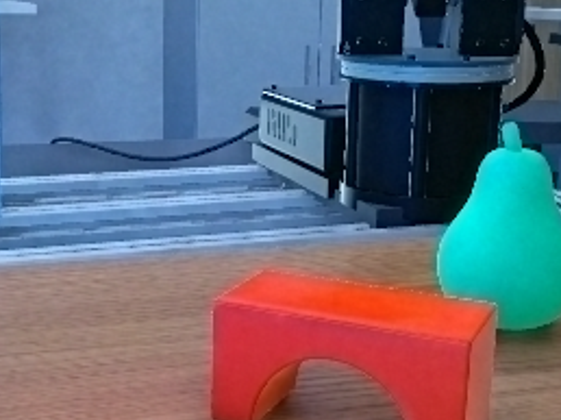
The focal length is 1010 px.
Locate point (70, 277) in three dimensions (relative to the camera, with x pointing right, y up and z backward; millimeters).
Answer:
(-72, -23, -344)

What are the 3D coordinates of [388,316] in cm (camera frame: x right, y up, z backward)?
(2.3, -2.3, -22.0)

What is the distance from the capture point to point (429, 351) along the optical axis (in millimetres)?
210

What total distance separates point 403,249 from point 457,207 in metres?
0.156

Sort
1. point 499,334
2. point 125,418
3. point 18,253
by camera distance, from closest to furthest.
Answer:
point 125,418, point 499,334, point 18,253

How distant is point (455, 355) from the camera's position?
0.208 m

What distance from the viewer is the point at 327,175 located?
59.9 cm

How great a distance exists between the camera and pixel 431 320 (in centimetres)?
21.8

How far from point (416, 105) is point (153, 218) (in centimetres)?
16.8

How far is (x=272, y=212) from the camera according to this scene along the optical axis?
0.618 m

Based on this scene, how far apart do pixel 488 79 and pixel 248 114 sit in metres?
0.422

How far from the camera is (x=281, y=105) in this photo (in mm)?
658

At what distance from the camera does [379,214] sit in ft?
1.774

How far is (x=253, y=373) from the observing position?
227 mm

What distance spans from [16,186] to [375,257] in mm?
326

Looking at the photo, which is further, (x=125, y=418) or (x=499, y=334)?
(x=499, y=334)

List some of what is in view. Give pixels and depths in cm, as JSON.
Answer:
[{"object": "red block", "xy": [416, 351], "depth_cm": 21.1}, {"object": "green pear", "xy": [540, 275], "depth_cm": 29.0}]
